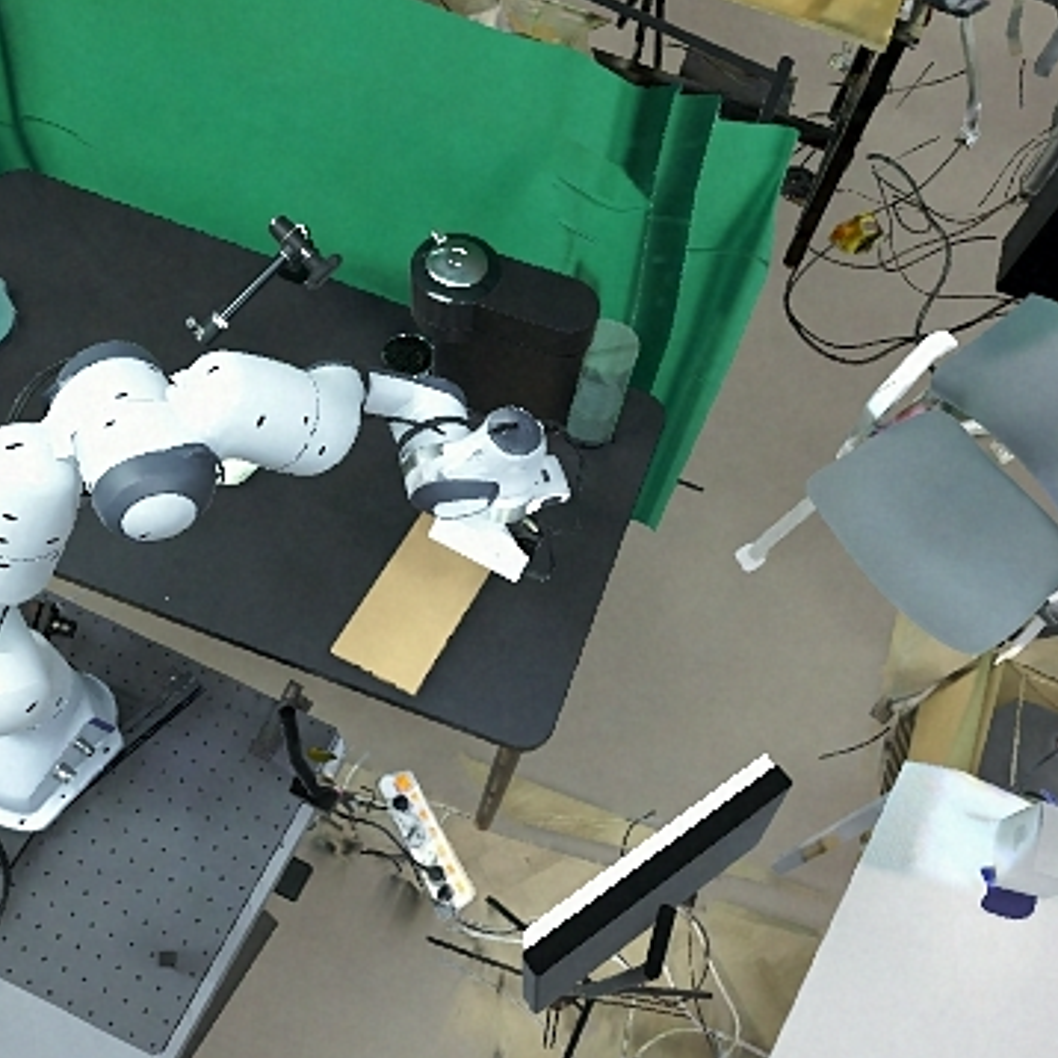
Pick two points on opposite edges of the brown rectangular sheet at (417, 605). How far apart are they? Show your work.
Physical span ≈ 14.9 cm
Edges: (375, 580), (454, 628)
Apparent span = √((454 − 375)² + (628 − 580)²) = 92 px
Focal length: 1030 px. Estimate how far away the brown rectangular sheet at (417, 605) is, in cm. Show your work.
Depth = focal length × physical span / apparent span = 1030 × 14.9 / 92 = 166.8 cm
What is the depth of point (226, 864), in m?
1.406
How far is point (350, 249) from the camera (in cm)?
195.1
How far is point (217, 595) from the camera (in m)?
1.584
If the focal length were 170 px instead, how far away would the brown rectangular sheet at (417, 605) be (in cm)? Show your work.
Depth = focal length × physical span / apparent span = 170 × 14.9 / 92 = 27.5 cm
